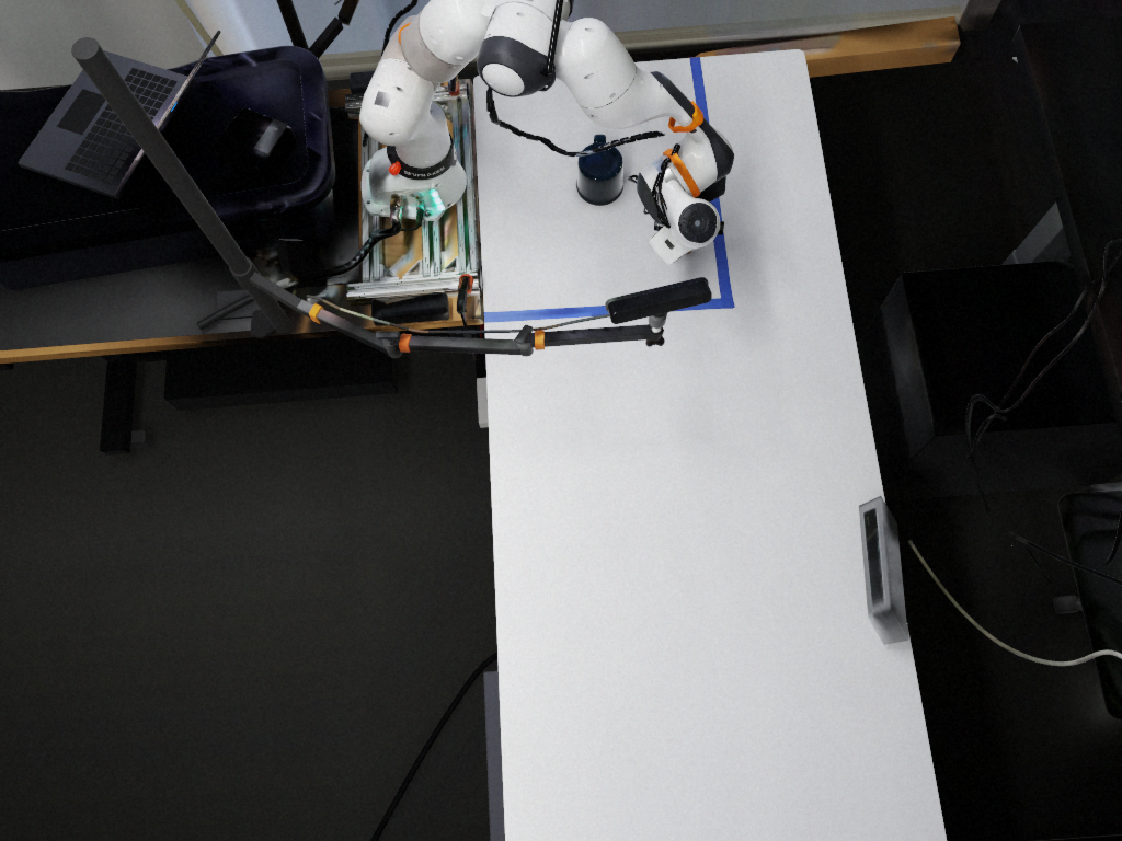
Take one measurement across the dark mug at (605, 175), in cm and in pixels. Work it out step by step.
True span ≈ 9.6 cm
Edge pixels: (577, 177), (623, 175)
Span in the image = √((623 - 577)² + (177 - 175)²) = 46 px
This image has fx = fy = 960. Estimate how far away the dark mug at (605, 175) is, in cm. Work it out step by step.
Distance from the camera = focal length × true span / span in the image = 960 × 9.6 / 46 = 200.3 cm
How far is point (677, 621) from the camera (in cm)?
178.4
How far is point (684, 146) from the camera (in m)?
1.706
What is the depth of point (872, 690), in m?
1.733
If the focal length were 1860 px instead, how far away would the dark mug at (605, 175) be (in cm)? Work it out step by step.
Distance from the camera = focal length × true span / span in the image = 1860 × 9.6 / 46 = 388.2 cm
